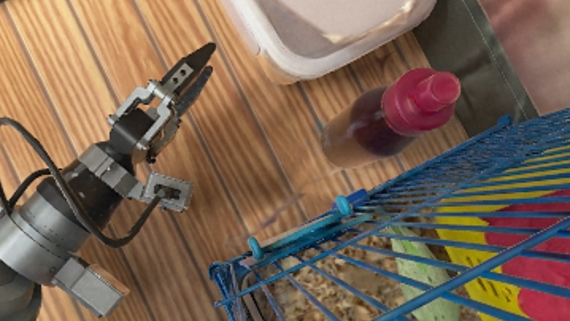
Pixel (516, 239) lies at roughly twenty-one centimetres from the camera.
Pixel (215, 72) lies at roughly fifty-four centimetres from the camera.
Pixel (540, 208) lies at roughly twenty centimetres from the camera.
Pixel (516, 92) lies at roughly forty-seven centimetres from the camera.
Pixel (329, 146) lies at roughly fifty centimetres from the camera.
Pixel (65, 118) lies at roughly fifty centimetres from the camera.
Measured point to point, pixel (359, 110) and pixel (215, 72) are twenty-one centimetres apart.
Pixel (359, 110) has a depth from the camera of forty centimetres.
